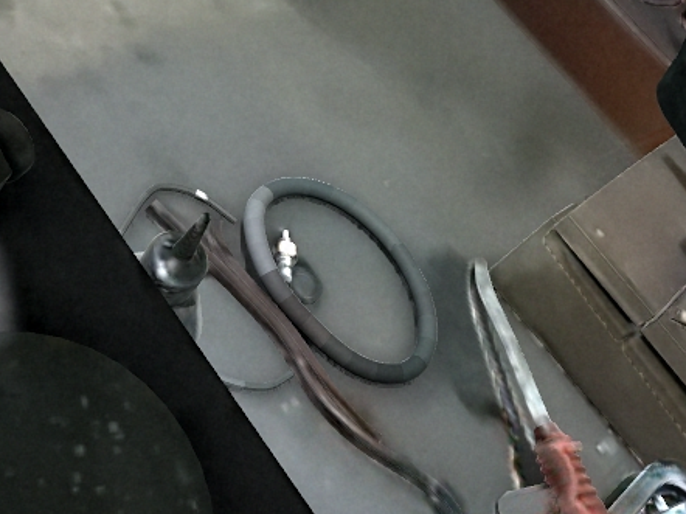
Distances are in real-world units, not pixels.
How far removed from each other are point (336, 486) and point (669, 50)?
0.53 m

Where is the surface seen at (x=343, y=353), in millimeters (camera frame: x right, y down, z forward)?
(0, 59, 568)

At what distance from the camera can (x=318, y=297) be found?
59.0 cm

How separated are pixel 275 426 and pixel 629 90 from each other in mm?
502

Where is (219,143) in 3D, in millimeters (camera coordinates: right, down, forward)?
(-86, -79, 624)

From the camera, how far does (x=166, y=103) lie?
619 mm

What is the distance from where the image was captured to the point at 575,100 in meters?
0.87

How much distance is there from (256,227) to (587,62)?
437 millimetres

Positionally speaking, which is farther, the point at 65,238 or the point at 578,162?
the point at 578,162

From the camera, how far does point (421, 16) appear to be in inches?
32.29

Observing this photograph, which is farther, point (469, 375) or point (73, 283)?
point (469, 375)

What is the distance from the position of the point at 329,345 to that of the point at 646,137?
17.19 inches

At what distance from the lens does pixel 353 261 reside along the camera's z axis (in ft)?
2.06

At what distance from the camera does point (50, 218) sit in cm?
15.0

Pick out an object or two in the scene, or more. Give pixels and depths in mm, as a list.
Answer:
- long brownish strips (308,384): 550 mm

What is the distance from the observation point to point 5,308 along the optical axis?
0.455 ft

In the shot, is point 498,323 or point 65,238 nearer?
point 65,238

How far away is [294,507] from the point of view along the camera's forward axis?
14.6cm
